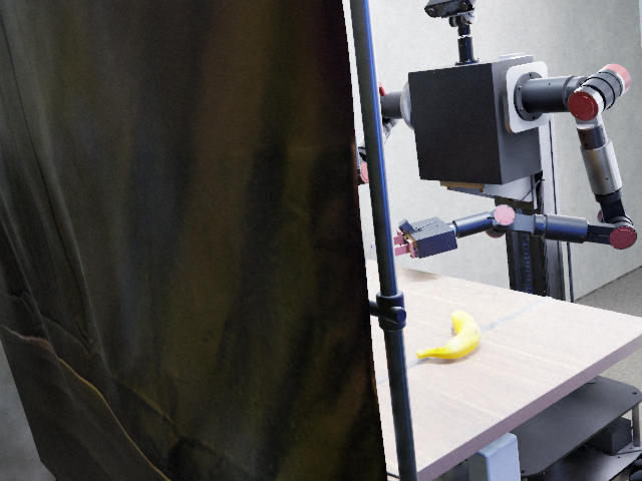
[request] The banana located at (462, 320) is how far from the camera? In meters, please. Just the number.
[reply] 1.18
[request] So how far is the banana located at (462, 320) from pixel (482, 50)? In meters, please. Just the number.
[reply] 2.06
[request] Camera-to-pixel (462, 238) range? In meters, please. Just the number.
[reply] 2.99
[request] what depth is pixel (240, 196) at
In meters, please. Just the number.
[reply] 0.65
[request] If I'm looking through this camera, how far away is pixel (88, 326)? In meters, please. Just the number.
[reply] 1.21
